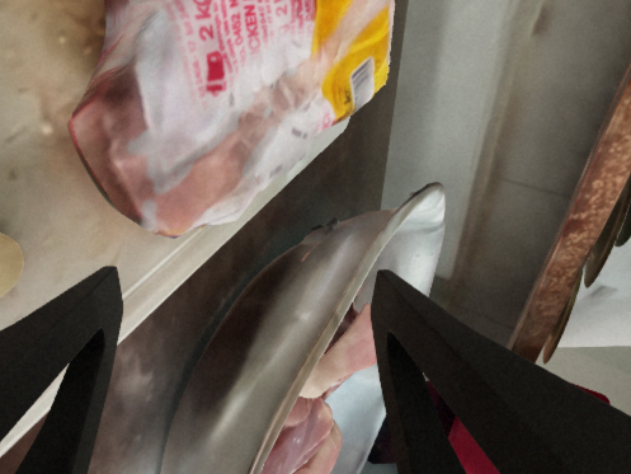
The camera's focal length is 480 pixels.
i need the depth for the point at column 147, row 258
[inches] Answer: 10 in
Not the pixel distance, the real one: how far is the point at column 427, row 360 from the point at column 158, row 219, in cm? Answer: 16 cm
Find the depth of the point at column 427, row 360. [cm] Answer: 9 cm
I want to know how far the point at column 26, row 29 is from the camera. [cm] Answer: 16 cm
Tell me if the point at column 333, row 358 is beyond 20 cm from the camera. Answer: yep
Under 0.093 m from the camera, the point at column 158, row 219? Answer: nope
